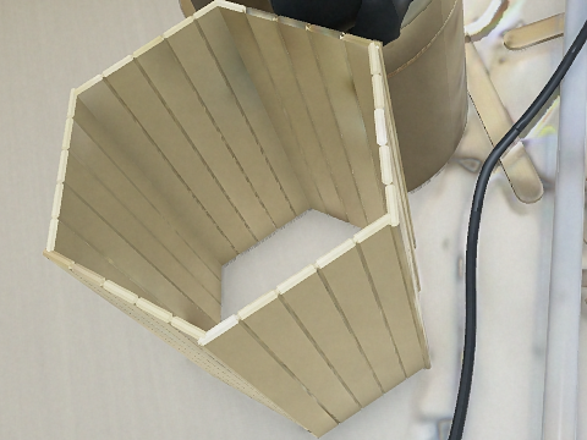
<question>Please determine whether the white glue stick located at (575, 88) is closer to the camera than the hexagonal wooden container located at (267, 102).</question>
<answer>No</answer>
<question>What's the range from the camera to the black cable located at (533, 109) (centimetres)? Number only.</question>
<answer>25.1</answer>
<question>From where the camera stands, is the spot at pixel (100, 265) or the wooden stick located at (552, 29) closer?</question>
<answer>spot at pixel (100, 265)</answer>
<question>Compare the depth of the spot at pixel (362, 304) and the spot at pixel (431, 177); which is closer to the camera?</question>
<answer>spot at pixel (362, 304)</answer>
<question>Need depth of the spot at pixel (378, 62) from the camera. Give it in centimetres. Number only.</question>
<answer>15.0</answer>
